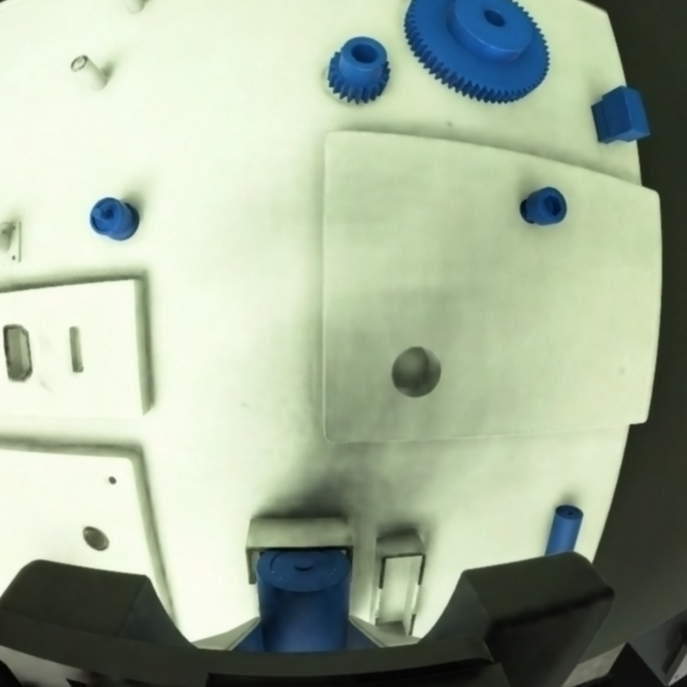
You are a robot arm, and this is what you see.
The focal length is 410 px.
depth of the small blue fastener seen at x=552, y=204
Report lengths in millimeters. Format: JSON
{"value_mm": 126}
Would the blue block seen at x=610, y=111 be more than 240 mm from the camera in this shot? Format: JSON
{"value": false}
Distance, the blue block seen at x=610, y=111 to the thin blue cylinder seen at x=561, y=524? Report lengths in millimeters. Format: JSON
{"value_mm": 184}
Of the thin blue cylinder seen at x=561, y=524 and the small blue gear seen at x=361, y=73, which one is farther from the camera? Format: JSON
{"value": "thin blue cylinder"}
